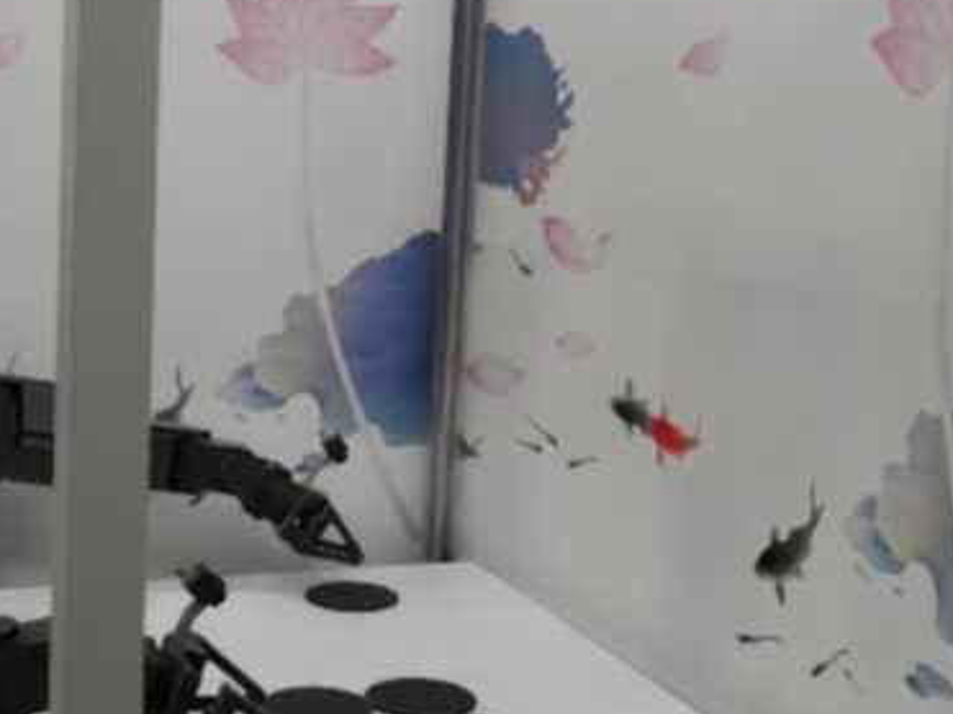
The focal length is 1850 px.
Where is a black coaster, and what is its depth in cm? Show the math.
Location: (340, 599)
Edges: (303, 595), (398, 595)
Size in the image = 398 - 303 = 95 px
True size ≈ 11.3 cm
Depth = focal length * true size / size in the image = 1850 * 11.3 / 95 = 220.1 cm
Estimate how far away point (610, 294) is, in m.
2.065
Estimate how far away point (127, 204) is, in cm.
93.6
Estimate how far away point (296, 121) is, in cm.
231.3
